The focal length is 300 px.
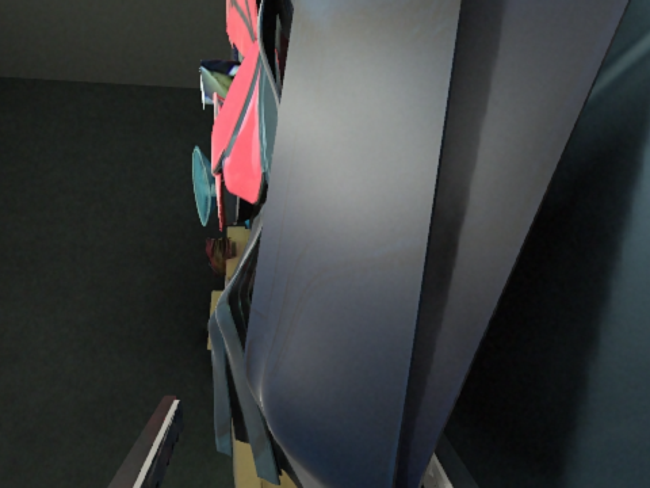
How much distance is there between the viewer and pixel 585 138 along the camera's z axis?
8.3 centimetres

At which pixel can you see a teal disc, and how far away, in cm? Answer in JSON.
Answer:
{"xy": [203, 180], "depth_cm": 113.8}

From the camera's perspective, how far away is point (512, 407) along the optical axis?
106 mm

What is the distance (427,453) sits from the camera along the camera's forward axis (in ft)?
0.286

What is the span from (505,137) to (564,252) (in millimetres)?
36

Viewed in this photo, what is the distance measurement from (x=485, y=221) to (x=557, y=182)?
0.026 meters

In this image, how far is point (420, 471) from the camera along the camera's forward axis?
0.289 feet

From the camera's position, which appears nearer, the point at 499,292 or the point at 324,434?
the point at 499,292

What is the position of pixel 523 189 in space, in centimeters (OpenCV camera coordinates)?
(4.5, -1.3, 7.6)

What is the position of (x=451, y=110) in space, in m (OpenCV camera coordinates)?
(0.034, -0.037, 0.089)

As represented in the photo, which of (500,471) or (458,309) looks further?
(500,471)

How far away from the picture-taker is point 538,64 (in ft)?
0.247

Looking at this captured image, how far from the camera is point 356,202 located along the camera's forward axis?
9.9cm

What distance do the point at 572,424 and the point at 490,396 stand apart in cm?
2.5

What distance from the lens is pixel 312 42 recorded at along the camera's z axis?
0.110 metres

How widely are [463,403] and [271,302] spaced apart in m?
0.087

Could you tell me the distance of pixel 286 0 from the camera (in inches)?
9.67
